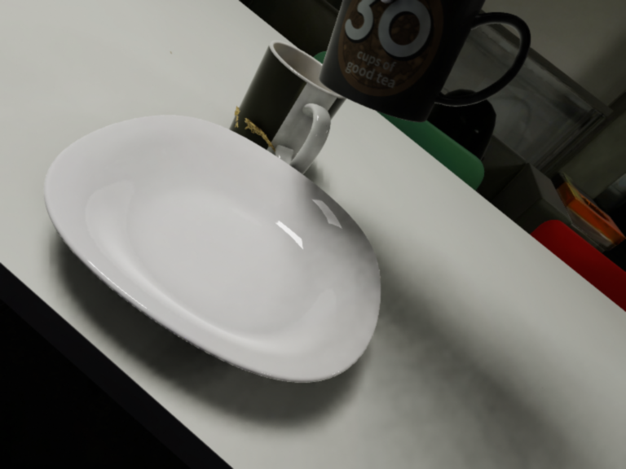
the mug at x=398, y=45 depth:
24.8 centimetres.
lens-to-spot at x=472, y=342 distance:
39.4 centimetres.
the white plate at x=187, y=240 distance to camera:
27.2 centimetres.
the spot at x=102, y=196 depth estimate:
22.9 centimetres.
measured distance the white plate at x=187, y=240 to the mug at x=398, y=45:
18.3 centimetres.
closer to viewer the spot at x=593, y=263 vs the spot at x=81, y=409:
The spot at x=81, y=409.
